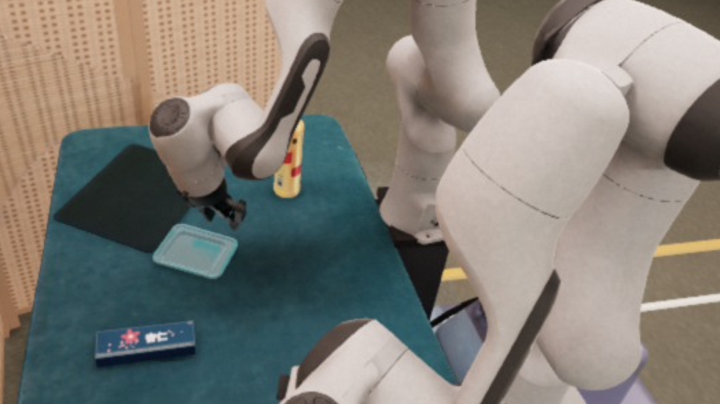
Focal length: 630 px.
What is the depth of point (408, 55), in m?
1.181
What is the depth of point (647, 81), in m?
0.511
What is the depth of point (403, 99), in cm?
121.1
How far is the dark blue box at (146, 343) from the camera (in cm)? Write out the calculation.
Physical span ~ 16.1 cm
Edge pixels: (96, 349), (195, 338)
Span in pixels = sqrt((195 - 96)**2 + (349 - 338)**2) = 100 px
Distance = focal length * physical span / span in pixels = 630 * 16.1 / 100 = 101.4 cm
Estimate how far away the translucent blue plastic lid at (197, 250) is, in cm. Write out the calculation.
Physical span ~ 14.2 cm
Edge pixels: (163, 241), (229, 260)
Span in pixels = sqrt((229 - 163)**2 + (260 - 241)**2) = 69 px
Distance = focal length * physical span / span in pixels = 630 * 14.2 / 69 = 129.7 cm
